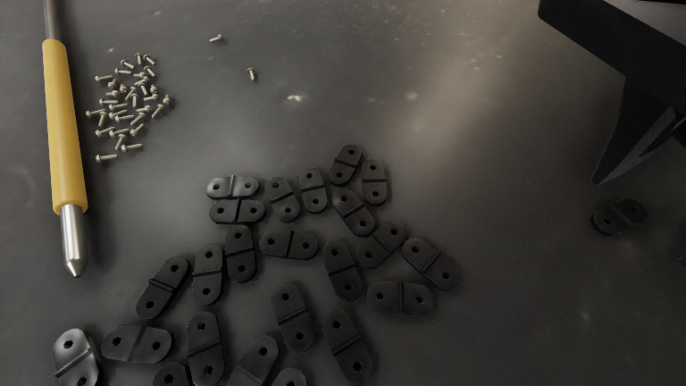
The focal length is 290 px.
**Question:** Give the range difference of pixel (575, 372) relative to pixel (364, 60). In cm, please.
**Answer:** About -8.1 centimeters

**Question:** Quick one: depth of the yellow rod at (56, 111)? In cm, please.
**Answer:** About 13.7 centimeters

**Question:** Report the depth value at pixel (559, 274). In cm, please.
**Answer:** About 10.3 centimeters

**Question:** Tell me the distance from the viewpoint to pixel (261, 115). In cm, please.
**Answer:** About 14.8 centimeters

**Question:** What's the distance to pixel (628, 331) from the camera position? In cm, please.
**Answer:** About 9.4 centimeters

